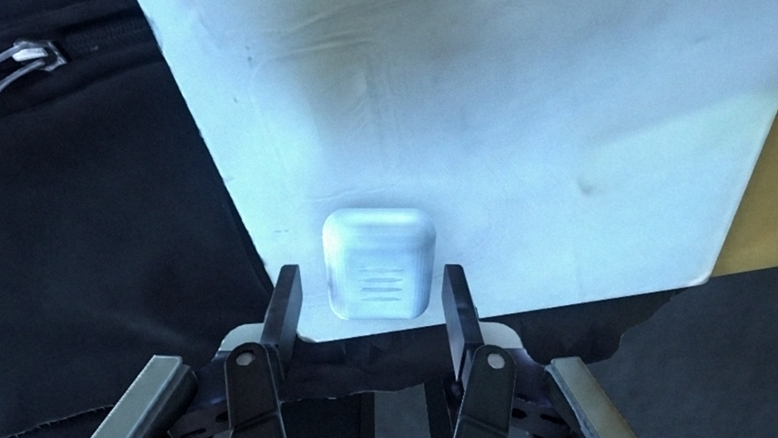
left or right of the jaws: pixel (540, 296)
Answer: right
How far apart are the fingertips and pixel (714, 135) in centimeters? Digits only.
Answer: 13.9
At what distance from the camera does pixel (540, 296) appear in centimeters? Digits only.
Answer: 17.2
